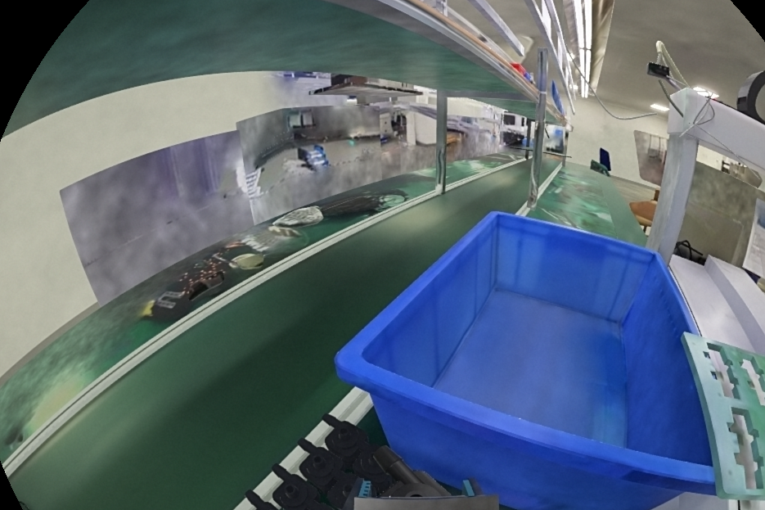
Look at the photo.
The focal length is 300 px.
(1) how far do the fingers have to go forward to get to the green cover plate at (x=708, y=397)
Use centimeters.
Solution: 1.9 cm
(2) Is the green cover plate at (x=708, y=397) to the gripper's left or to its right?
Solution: Right
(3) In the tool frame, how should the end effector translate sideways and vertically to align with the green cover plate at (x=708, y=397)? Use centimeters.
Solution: 25.2 cm right and 2.2 cm up
